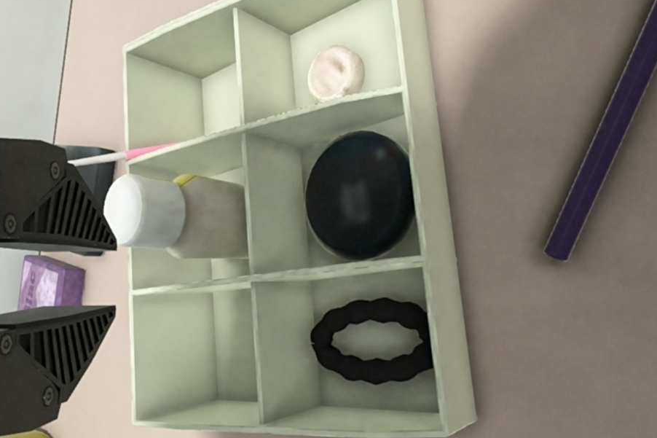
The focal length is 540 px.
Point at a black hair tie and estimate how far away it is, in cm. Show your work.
Position in the image: (341, 321)
Endpoints: (365, 300), (375, 385)
Size in pixels = sqrt((375 - 365)^2 + (385 - 300)^2) = 86 px
Actual size: about 4.0 cm
Depth = focal length * actual size / size in pixels = 540 * 4.0 / 86 = 25.1 cm
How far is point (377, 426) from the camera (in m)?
0.23
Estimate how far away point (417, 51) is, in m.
0.25
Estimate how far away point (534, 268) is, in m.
0.23
